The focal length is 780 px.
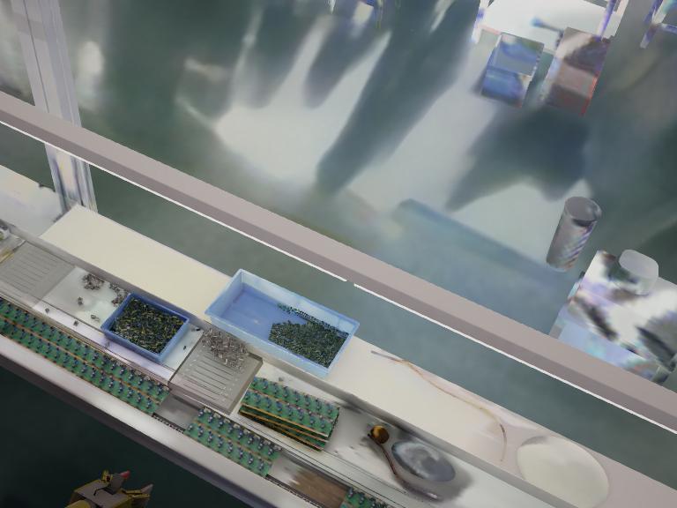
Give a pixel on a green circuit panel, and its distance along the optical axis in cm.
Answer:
(129, 387), 206.4 cm

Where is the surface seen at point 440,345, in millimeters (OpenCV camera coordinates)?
(419, 376, 3193)

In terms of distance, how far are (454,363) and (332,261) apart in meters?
1.802

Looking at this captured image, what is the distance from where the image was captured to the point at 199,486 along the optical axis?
268.5 centimetres

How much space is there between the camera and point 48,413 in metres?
2.818

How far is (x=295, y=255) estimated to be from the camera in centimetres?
149.5

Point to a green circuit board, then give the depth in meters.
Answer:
(204,427), 2.020 meters

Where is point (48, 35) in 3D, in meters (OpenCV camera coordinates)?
(-0.817, -0.613, 2.179)

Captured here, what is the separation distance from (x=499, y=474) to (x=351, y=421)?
402 millimetres

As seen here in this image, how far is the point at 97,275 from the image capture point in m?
2.304

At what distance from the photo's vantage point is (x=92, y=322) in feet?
7.203

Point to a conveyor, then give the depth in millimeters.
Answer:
[178,443], 1978 millimeters

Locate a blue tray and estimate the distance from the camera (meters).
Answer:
[251, 295], 2.447 meters

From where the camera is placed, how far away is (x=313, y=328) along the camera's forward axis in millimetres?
2382

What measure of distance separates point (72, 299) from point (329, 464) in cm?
89.0

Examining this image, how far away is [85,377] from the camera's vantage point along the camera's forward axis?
208.4cm

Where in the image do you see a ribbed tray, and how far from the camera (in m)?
(204, 380), 2.074 m

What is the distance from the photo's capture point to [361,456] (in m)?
1.993

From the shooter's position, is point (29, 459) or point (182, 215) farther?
point (182, 215)

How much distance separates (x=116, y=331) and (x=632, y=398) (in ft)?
4.580

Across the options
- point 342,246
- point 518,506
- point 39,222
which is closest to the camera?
point 342,246

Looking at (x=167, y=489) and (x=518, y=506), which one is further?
(x=167, y=489)
